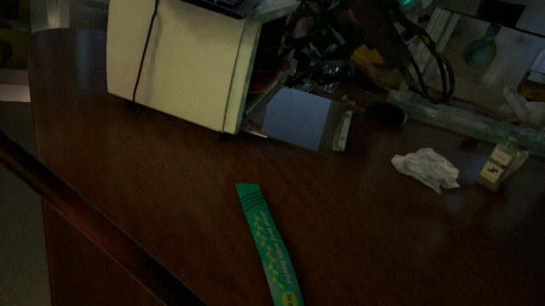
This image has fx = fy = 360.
the small clear jar near (496, 164) broader than 90 mm
Answer:
nope
How long is the small clear jar near (496, 164) physically?
Answer:
Maybe 93 mm.
depth of the green flat packet
Answer:
It's roughly 348 mm from the lens.
I want to know how far the small clear jar near (496, 164) is from the camera.
Answer:
647 mm from the camera.
